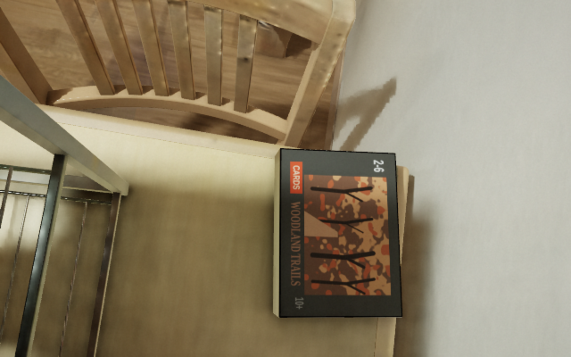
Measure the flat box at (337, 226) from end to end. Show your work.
Physical size ≈ 19.3 cm
Endpoints: (337, 151), (337, 317)
Size in pixels = 317 - 151 = 166 px
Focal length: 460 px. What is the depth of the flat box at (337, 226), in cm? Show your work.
Depth = focal length * physical size / size in pixels = 460 * 19.3 / 166 = 53.5 cm
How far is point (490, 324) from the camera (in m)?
0.429
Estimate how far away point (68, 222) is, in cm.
54.3
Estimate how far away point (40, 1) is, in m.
1.361
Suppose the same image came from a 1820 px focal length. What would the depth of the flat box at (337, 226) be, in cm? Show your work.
Depth = focal length * physical size / size in pixels = 1820 * 19.3 / 166 = 211.6 cm
